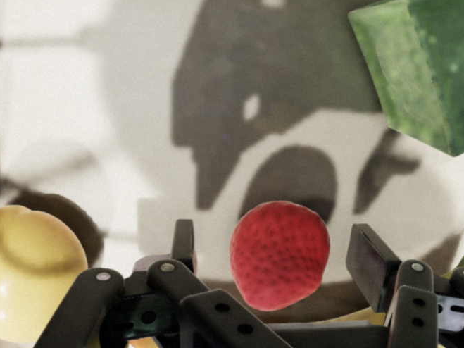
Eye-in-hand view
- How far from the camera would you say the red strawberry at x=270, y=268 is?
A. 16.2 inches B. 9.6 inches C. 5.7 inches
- C.
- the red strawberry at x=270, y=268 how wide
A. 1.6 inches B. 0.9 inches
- A.
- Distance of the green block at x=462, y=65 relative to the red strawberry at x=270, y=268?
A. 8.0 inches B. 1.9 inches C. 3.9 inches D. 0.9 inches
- C.
